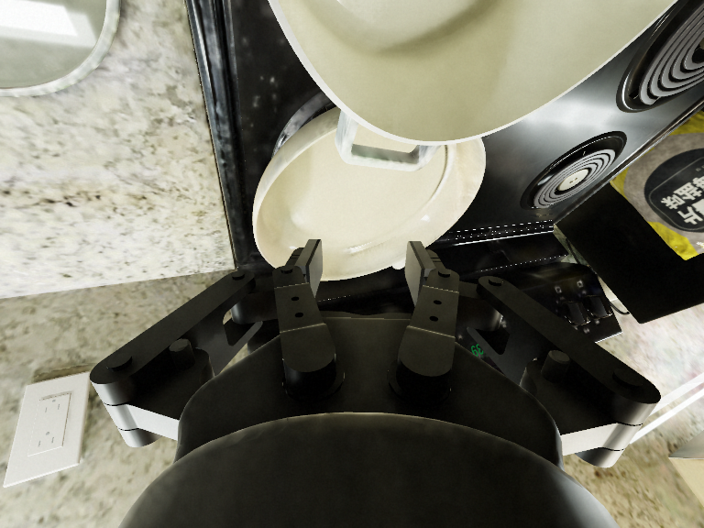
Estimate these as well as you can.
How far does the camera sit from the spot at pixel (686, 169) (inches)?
The camera is 20.1 in from the spot at pixel (686, 169).
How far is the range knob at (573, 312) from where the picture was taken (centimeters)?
The depth is 55.0 cm.
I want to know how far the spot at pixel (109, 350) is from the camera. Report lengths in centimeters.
Roughly 43.0 cm from the viewpoint.
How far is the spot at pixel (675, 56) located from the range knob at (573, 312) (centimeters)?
Close to 41.3 cm.
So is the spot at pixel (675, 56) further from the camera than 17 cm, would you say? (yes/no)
yes
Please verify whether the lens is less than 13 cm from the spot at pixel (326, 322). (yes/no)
yes
